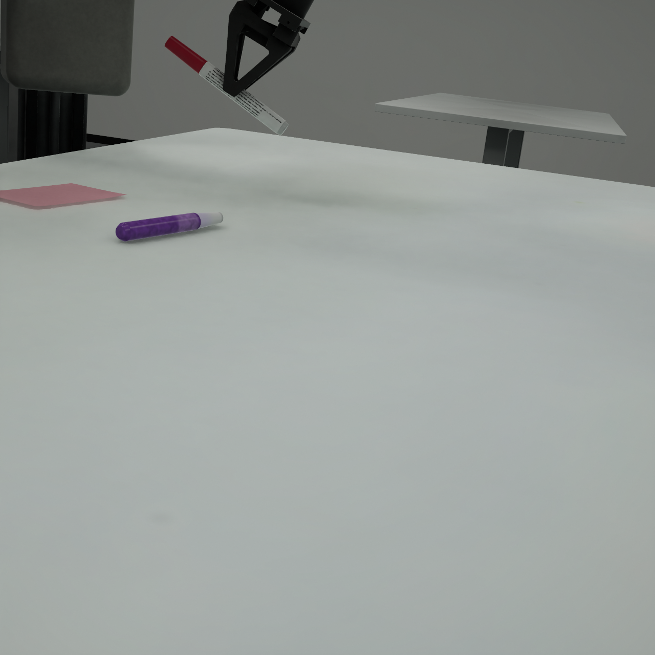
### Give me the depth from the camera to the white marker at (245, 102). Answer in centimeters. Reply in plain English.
The z-distance from the camera to the white marker at (245, 102) is 95.8 cm.

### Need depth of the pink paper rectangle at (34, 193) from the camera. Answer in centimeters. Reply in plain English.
Looking through the camera, the pink paper rectangle at (34, 193) is about 89.4 cm away.

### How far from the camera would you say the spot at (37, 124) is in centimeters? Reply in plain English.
Along the camera's viewing axis, the spot at (37, 124) is 138.2 cm out.

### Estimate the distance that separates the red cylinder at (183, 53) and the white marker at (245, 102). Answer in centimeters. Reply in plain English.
Between the red cylinder at (183, 53) and the white marker at (245, 102), the distance is 7.8 cm.

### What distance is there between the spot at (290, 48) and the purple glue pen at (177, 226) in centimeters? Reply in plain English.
A straight line from the spot at (290, 48) to the purple glue pen at (177, 226) would be 24.7 cm long.

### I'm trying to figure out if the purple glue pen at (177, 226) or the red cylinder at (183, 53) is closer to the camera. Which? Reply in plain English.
Measured from the camera, the closer of the purple glue pen at (177, 226) and the red cylinder at (183, 53) is the purple glue pen.

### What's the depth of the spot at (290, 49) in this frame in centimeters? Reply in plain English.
The range from the camera to the spot at (290, 49) is 92.7 cm.

